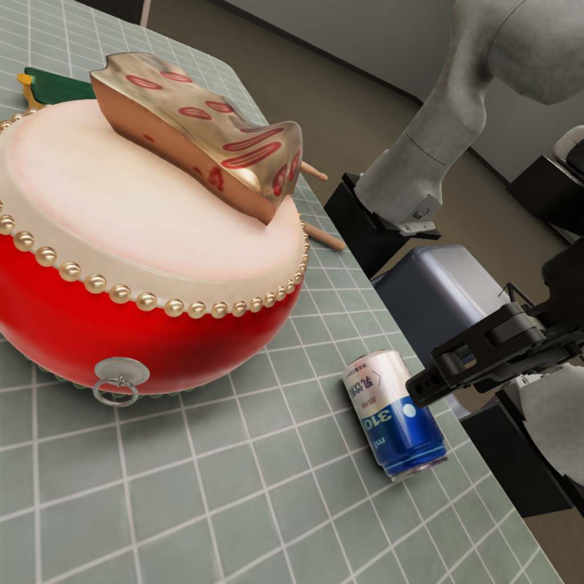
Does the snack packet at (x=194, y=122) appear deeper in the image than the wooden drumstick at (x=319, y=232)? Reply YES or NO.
NO
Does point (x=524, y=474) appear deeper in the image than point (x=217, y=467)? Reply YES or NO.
YES
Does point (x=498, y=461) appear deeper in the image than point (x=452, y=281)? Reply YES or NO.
NO
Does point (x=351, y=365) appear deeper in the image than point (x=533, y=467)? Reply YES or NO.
NO
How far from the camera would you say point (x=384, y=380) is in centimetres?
32.4 centimeters
